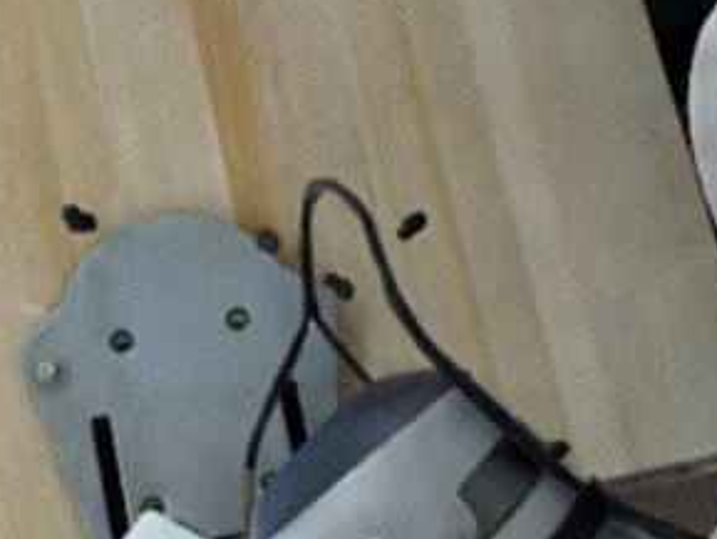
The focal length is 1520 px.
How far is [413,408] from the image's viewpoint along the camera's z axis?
0.56 meters

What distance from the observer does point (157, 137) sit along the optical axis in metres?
0.95

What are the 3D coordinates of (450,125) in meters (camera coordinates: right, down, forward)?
(0.058, -0.091, 0.971)

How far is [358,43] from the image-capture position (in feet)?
3.21

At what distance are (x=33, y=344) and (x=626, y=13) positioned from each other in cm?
43.8

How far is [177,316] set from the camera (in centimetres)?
89.8

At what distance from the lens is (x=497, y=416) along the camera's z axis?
55.1 cm

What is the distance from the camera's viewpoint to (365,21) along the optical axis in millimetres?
982

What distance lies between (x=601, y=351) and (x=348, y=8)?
0.27 metres

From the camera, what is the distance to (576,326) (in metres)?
0.95

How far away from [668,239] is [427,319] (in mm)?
163

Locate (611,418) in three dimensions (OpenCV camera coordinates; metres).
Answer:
(0.153, 0.090, 0.934)

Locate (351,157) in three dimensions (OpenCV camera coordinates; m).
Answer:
(-0.005, -0.070, 0.957)

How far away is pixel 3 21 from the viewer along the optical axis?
3.131 ft

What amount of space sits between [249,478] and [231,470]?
187 millimetres

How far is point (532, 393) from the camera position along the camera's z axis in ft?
3.06
